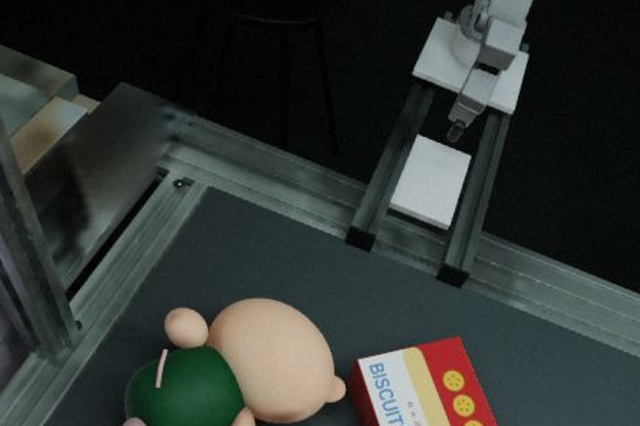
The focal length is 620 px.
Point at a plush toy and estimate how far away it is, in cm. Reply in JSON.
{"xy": [181, 396], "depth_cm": 44.4}
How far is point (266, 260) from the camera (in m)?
0.629
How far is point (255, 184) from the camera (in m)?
0.684
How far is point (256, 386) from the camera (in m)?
0.470
